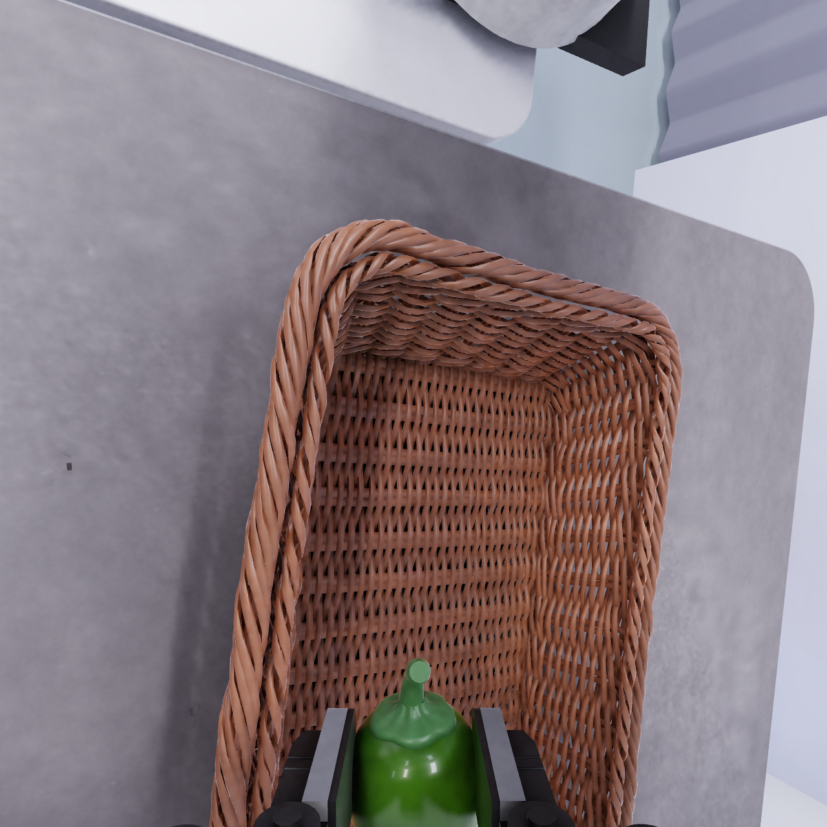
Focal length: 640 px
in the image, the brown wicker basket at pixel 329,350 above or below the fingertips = above
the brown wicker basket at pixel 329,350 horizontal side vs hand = left
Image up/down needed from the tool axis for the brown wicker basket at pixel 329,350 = up
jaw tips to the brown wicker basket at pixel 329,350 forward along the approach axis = 1.8 inches
